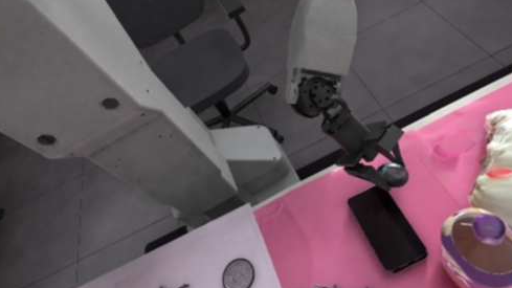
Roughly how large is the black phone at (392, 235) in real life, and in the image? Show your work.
True size ≈ 15.3 cm
Endpoints: (366, 189), (408, 263)
Size in the image = √((408 - 366)² + (263 - 189)²) = 85 px
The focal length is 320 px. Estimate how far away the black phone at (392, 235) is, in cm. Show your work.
Depth = focal length · true size / size in the image = 320 · 15.3 / 85 = 57.6 cm
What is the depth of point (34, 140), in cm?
51.8
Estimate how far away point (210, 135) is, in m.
1.22
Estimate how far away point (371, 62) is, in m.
1.84
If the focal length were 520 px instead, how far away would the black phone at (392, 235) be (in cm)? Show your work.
Depth = focal length · true size / size in the image = 520 · 15.3 / 85 = 93.6 cm
